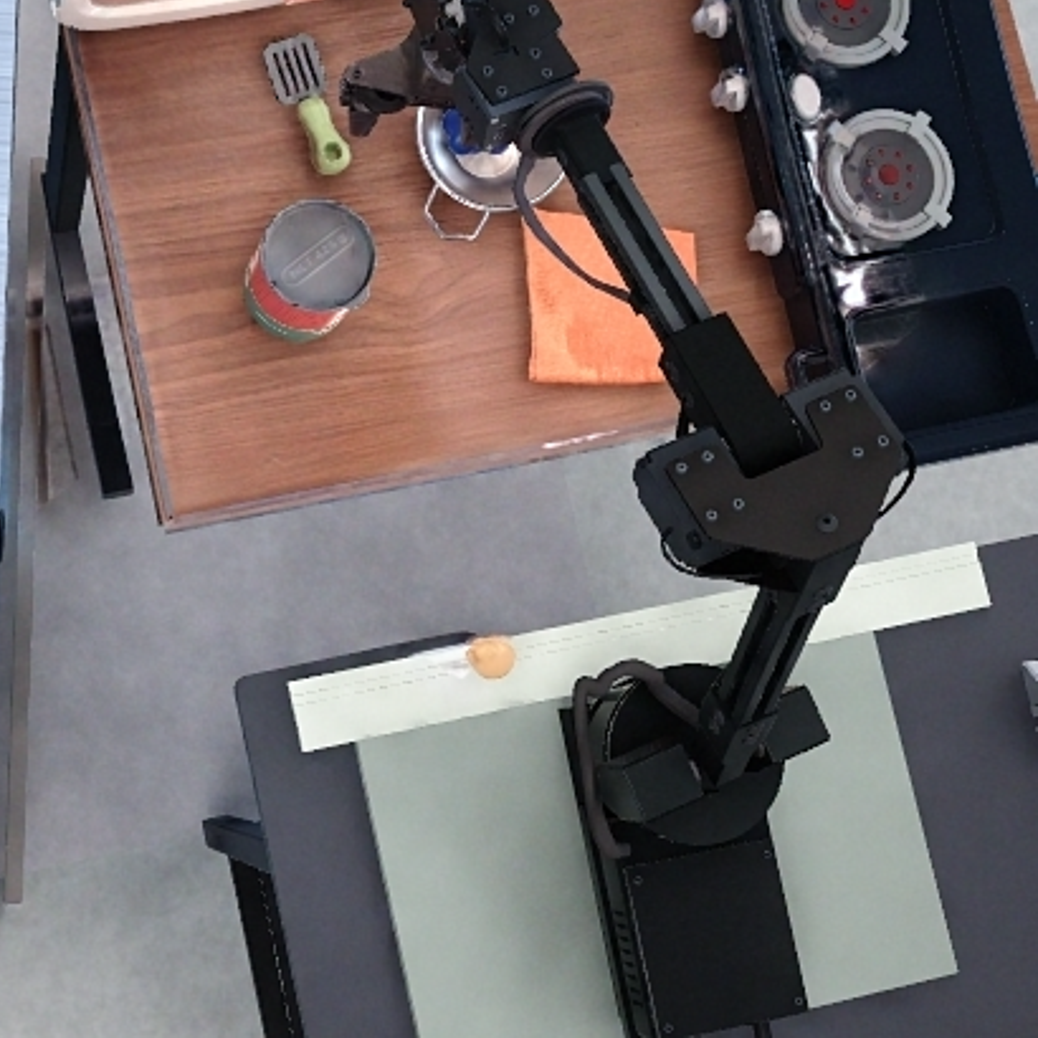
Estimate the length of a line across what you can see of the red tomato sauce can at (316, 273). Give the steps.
Physical span ≈ 6.7 cm
Edge pixels: (258, 244), (366, 298)
Span in the image = √((366 − 258)² + (298 − 244)²) = 121 px
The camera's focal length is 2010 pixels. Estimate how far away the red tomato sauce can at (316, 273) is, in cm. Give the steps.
Distance from the camera = focal length × physical span / span in the image = 2010 × 6.7 / 121 = 111.3 cm
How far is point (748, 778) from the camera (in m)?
1.07
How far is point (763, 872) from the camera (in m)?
1.10
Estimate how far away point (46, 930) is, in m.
1.78
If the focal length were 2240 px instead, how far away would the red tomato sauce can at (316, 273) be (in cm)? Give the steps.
Distance from the camera = focal length × physical span / span in the image = 2240 × 6.7 / 121 = 124.0 cm
